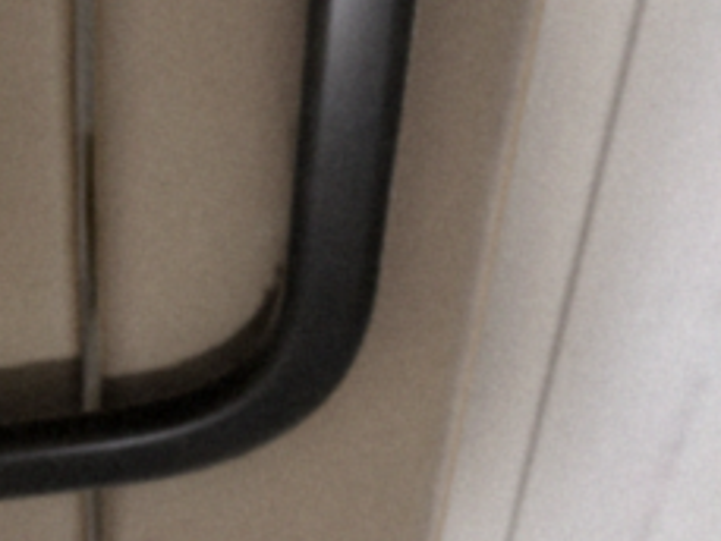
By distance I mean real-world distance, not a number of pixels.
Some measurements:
Tell me how far it is between the spot at column 45, row 259 and the spot at column 521, row 64. Answer: ~4.7 inches
Tell me how far it is between the spot at column 7, row 511 and the spot at column 133, row 51. Answer: ~6.4 inches
Tell me how far it is between the spot at column 691, row 114 and the spot at column 306, row 86. Answer: ~24.0 inches
Let me know the depth of the spot at column 221, row 448. Answer: ~16.8 inches
Tell me which of the spot at column 45, row 259 and the spot at column 691, row 114 sits nearer to the lens. Answer: The spot at column 45, row 259
Is it the spot at column 7, row 511 or the spot at column 521, row 64 that's farther from the camera? Answer: The spot at column 7, row 511
i need the depth for the spot at column 133, row 51 Answer: ~14.3 inches
Depth estimate for the spot at column 306, row 86, please. Answer: ~13.9 inches
